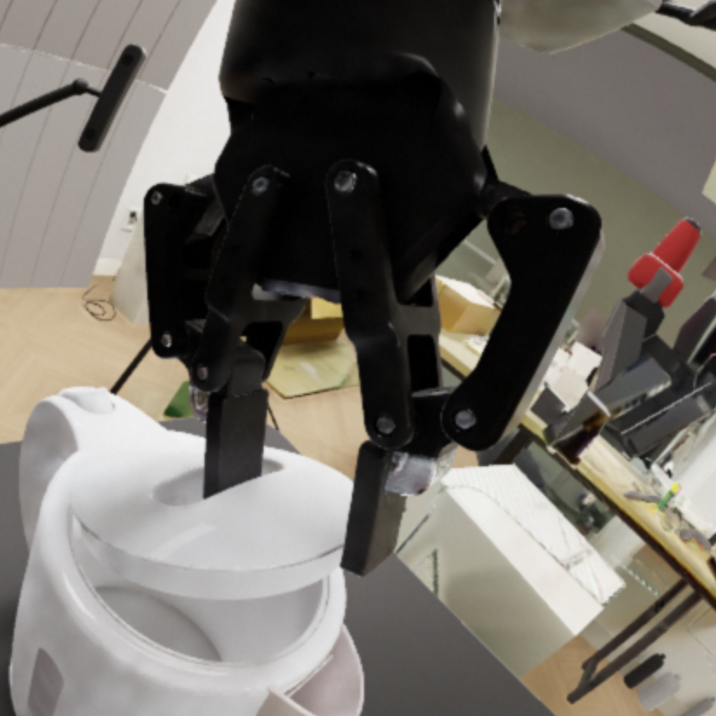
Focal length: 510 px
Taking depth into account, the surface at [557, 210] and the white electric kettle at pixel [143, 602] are 0.300 metres apart.
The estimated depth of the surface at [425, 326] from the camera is 0.130 metres.
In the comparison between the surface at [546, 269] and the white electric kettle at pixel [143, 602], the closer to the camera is the surface at [546, 269].
